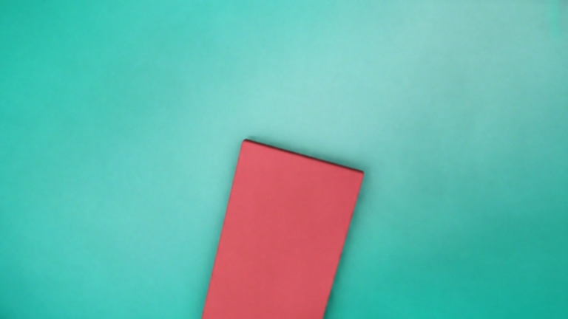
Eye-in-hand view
Depth estimate for point x=282, y=276, please. Report lengths in metres. A rough figure will do. Number only. Answer: 0.19
Please give distance of point x=61, y=193 from point x=83, y=111. Report lengths in metres. A rough figure will do. Number only. Answer: 0.03
Camera distance of point x=61, y=193, in metres? A rough figure will do. Number only. Answer: 0.20
How far is point x=115, y=57 from me, looking through this camera, in metres? A rough figure will do. Number only. Answer: 0.19
please estimate depth for point x=288, y=204
Report lengths in metres. A rough figure will do. Number only. Answer: 0.19
Estimate the camera's range to point x=83, y=111. Report lengths in metres. A rough figure will do. Number only. Answer: 0.20
Is point x=529, y=311 less than 0.3 m away from where the picture was taken? Answer yes or no. Answer: yes
At what distance from the camera does point x=400, y=18 appear, in metres? A rough figure will do. Number only. Answer: 0.17
